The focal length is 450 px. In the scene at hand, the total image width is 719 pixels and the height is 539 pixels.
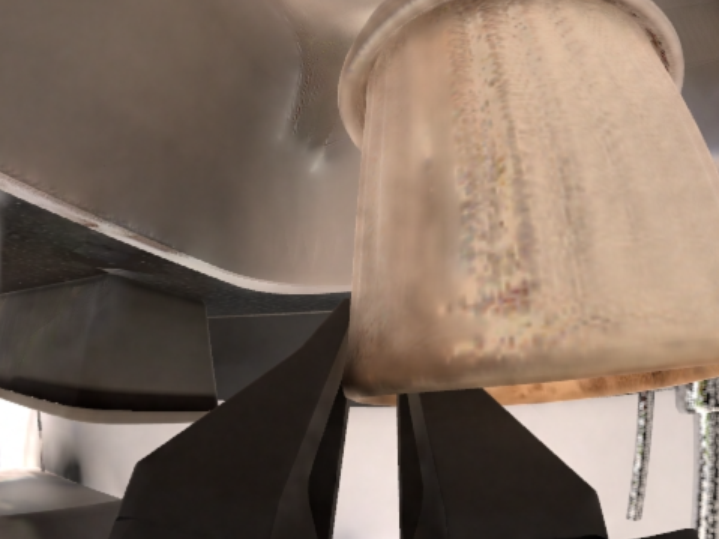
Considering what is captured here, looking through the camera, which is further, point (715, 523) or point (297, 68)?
point (297, 68)

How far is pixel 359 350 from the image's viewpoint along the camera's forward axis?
79 mm

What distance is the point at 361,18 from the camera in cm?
33.6

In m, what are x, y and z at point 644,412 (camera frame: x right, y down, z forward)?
(0.163, 0.083, 0.215)

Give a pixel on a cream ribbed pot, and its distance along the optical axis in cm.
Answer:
[601,264], 5.4 cm

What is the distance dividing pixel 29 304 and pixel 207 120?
10.24 inches

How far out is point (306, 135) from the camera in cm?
35.0

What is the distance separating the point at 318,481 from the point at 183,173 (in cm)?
21.1

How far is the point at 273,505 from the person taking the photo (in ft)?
0.143

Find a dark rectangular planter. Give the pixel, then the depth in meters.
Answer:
(32, 335), 0.323 meters

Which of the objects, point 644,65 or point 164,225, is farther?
point 164,225

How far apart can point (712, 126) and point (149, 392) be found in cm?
41.0

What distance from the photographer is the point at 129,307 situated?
1.011 feet

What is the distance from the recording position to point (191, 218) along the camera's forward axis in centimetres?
25.7

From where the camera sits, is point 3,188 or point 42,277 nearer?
point 3,188

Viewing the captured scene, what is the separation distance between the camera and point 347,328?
95 mm

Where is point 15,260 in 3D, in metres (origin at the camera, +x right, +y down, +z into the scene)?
(-0.255, -0.006, 0.269)

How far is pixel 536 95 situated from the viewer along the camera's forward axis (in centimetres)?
6.8

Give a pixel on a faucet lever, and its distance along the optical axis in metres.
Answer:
(644, 458), 0.209 metres

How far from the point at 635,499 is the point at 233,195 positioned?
12.62 inches
